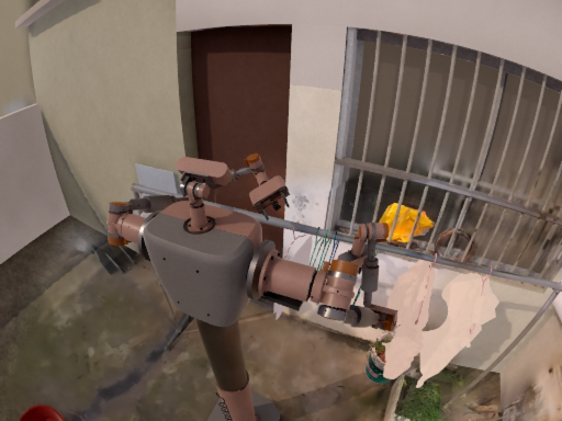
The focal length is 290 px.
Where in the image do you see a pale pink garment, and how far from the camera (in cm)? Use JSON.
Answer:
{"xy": [408, 281], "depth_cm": 137.9}

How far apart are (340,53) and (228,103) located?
899 millimetres

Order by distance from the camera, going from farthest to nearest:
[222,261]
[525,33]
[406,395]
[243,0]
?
[406,395]
[243,0]
[525,33]
[222,261]

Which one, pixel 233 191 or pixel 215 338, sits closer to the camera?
pixel 215 338

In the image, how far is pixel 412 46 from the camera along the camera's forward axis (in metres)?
1.23

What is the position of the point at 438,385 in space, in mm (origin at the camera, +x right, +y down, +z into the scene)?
(1188, 1321, 1685)

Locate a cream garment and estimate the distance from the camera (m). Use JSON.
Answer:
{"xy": [447, 346], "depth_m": 1.095}

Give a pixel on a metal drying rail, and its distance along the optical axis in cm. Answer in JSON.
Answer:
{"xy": [536, 281], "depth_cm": 93.6}

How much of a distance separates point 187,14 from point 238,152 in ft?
3.51

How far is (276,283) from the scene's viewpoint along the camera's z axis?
707 mm

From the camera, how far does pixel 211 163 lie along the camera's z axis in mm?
706

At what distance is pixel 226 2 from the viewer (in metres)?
1.40

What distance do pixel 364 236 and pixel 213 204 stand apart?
77.1 centimetres

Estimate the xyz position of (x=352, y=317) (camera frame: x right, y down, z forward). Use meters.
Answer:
(0.198, 0.295, 0.746)

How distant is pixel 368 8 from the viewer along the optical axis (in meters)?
1.15

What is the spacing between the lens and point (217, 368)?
42.40 inches

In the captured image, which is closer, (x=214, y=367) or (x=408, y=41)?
(x=214, y=367)

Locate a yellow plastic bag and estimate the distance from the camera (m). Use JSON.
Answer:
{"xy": [409, 214], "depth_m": 1.677}

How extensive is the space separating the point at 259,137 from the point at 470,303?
1633 mm

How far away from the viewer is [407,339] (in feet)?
3.61

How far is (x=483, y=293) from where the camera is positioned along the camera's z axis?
3.382ft
